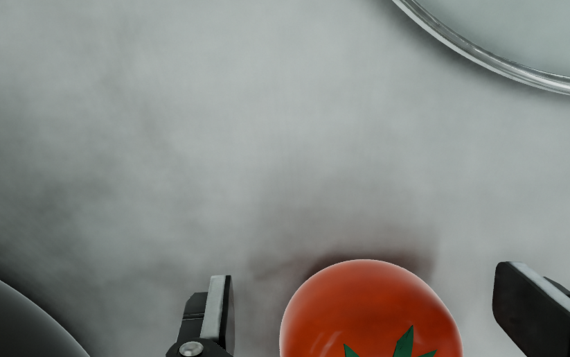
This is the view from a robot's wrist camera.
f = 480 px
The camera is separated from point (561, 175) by 0.176 m.
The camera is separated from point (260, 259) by 0.176 m.
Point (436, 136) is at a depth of 0.169 m.
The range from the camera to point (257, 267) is 0.177 m.
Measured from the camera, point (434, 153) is 0.170 m away.
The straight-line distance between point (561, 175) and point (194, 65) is 0.135 m.
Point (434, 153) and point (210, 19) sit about 0.089 m from each other.
